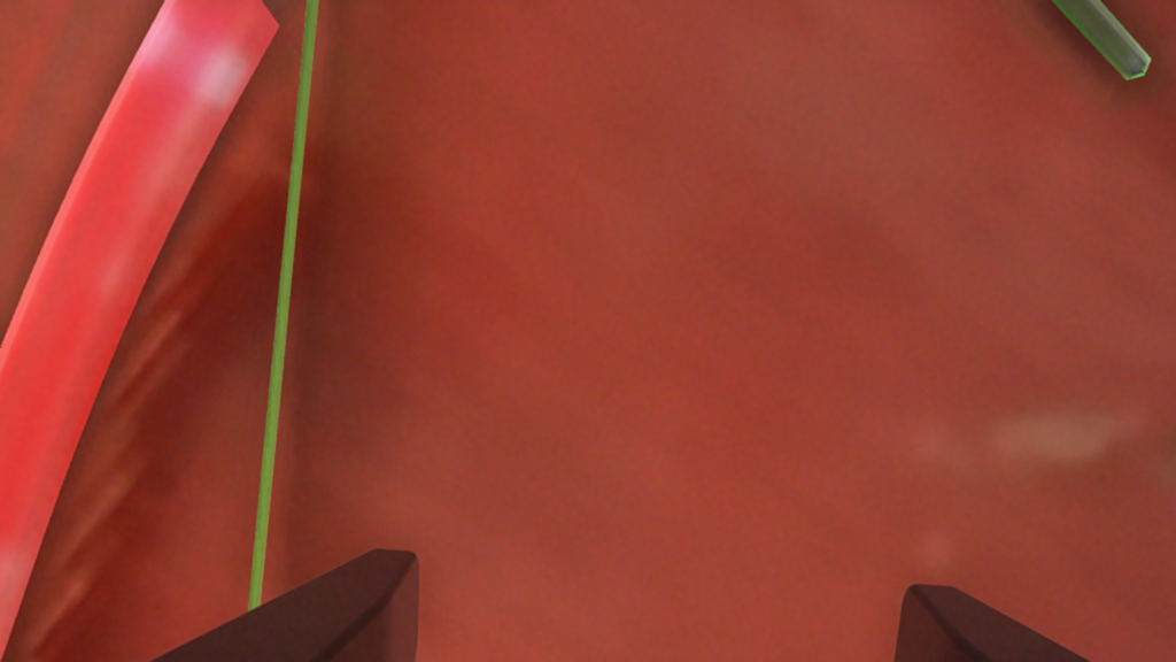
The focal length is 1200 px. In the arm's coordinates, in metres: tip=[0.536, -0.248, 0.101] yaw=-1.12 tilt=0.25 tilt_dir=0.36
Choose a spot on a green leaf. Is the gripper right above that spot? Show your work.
Green leaf: at (298, 143)
Spot straight below the gripper: (637, 544)
Error right in the image ≈ -0.043 m
Error up in the image ≈ 0.045 m
Image right, in the arm's axes = (cos(yaw), sin(yaw)) = (cos(-1.12), sin(-1.12)) = (0.436, -0.900)
Image up, in the arm's axes = (-sin(yaw), cos(yaw)) = (0.900, 0.436)
Move = error right × image right + error up × image up = -0.043 × (0.436, -0.900) + 0.045 × (0.900, 0.436) = (0.022, 0.058) m
Target = tip + move = (0.536, -0.248) + (0.022, 0.058) = (0.558, -0.190) m
Distance to move = √(0.022² + 0.058²) = 0.062 m
Lined up (within 0.02 m)? 0.062 ≥ 0.02, so no
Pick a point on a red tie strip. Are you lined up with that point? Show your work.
Red tie strip: at (208, 82)
Spot straight below the gripper: (637, 544)
Error right in the image ≈ -0.050 m
Error up in the image ≈ 0.050 m
Image right, in the arm's axes = (cos(yaw), sin(yaw)) = (cos(-1.12), sin(-1.12)) = (0.436, -0.900)
Image up, in the arm's axes = (-sin(yaw), cos(yaw)) = (0.900, 0.436)
Move = error right × image right + error up × image up = -0.050 × (0.436, -0.900) + 0.050 × (0.900, 0.436) = (0.023, 0.067) m
Target = tip + move = (0.536, -0.248) + (0.023, 0.067) = (0.559, -0.181) m
Distance to move = √(0.023² + 0.067²) = 0.071 m
Lined up (within 0.02 m)? 0.071 ≥ 0.02, so no
